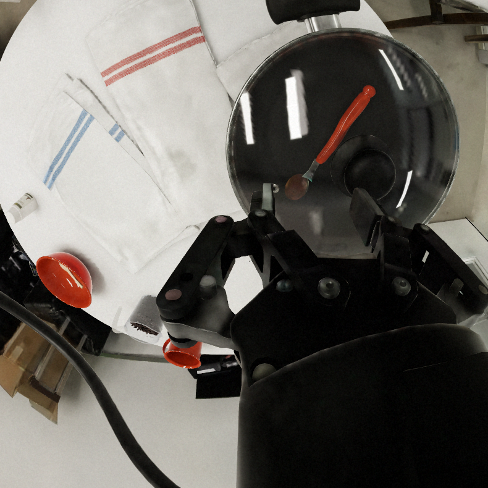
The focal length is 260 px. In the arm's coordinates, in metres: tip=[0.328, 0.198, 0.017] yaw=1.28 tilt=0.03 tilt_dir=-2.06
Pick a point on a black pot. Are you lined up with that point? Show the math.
Black pot: at (307, 11)
Spot straight below the gripper: (303, 168)
Gap right in the picture ≈ 0.001 m
Gap up in the picture ≈ 0.137 m
Picture right, in the arm's axes = (cos(yaw), sin(yaw)) = (cos(1.28), sin(1.28)) = (0.287, 0.958)
Picture up, in the arm's axes = (-sin(yaw), cos(yaw)) = (-0.958, 0.287)
Move = gap right · picture right + gap up · picture up = 0.001 · (0.287, 0.958) + 0.137 · (-0.958, 0.287) = (-0.131, 0.040) m
Goal = tip + move = (0.328, 0.198) + (-0.131, 0.040) = (0.197, 0.238) m
Distance to move = √((-0.131)² + 0.040²) = 0.137 m
Lined up (within 0.02 m)? 0.137 ≥ 0.02, so no
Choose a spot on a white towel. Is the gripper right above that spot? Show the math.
White towel: at (155, 65)
Spot straight below the gripper: (303, 168)
Gap right in the picture ≈ -0.176 m
Gap up in the picture ≈ 0.100 m
Picture right, in the arm's axes = (cos(yaw), sin(yaw)) = (cos(1.28), sin(1.28)) = (0.287, 0.958)
Picture up, in the arm's axes = (-sin(yaw), cos(yaw)) = (-0.958, 0.287)
Move = gap right · picture right + gap up · picture up = -0.176 · (0.287, 0.958) + 0.100 · (-0.958, 0.287) = (-0.146, -0.140) m
Goal = tip + move = (0.328, 0.198) + (-0.146, -0.140) = (0.182, 0.058) m
Distance to move = √((-0.146)² + (-0.140)²) = 0.202 m
Lined up (within 0.02 m)? 0.202 ≥ 0.02, so no
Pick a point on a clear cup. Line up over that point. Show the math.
Clear cup: at (149, 309)
Spot straight below the gripper: (303, 168)
Gap right in the picture ≈ -0.262 m
Gap up in the picture ≈ -0.336 m
Picture right, in the arm's axes = (cos(yaw), sin(yaw)) = (cos(1.28), sin(1.28)) = (0.287, 0.958)
Picture up, in the arm's axes = (-sin(yaw), cos(yaw)) = (-0.958, 0.287)
Move = gap right · picture right + gap up · picture up = -0.262 · (0.287, 0.958) + (-0.336) · (-0.958, 0.287) = (0.247, -0.347) m
Goal = tip + move = (0.328, 0.198) + (0.247, -0.347) = (0.575, -0.149) m
Distance to move = √(0.247² + (-0.347)²) = 0.426 m
Lined up before moving (within 0.02 m)? 0.426 ≥ 0.02, so no
